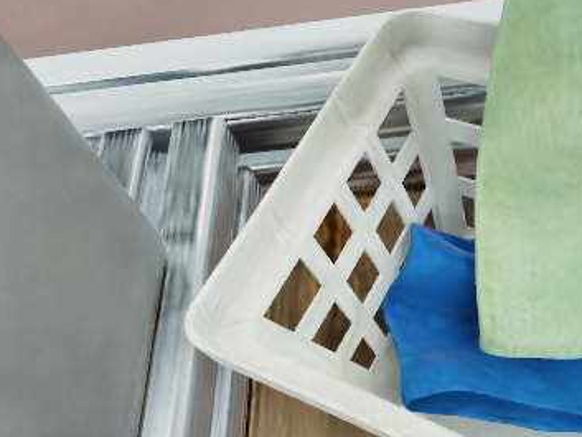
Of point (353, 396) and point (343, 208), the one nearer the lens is point (353, 396).
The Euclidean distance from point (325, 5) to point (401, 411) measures 41cm.
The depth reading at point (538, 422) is 13cm.
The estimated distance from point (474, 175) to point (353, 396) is 11cm.
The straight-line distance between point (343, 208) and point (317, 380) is 5cm.
